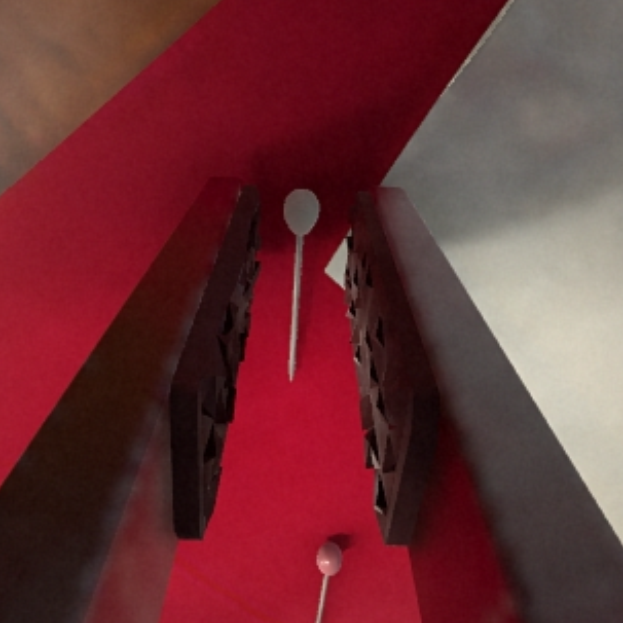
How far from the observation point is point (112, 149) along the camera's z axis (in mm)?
65

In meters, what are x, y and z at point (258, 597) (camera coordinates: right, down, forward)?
(-0.014, 0.066, 0.142)

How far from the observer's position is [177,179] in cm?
7.0

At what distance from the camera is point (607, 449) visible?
0.399 ft

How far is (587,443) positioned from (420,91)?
95 mm

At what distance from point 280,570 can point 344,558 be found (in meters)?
0.02

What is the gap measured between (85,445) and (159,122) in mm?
51

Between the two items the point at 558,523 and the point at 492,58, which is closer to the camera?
the point at 558,523

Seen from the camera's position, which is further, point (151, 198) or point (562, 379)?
point (562, 379)

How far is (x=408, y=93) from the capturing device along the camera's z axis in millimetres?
65

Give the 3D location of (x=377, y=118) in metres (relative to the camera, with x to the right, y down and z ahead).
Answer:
(0.010, -0.032, 0.067)

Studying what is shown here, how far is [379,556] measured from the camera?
139mm

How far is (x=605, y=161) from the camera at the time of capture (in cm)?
7.3

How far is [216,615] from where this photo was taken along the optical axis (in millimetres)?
144

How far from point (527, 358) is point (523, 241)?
0.03 m

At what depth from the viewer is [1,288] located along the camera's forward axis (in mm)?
78

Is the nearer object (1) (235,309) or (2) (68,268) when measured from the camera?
(1) (235,309)
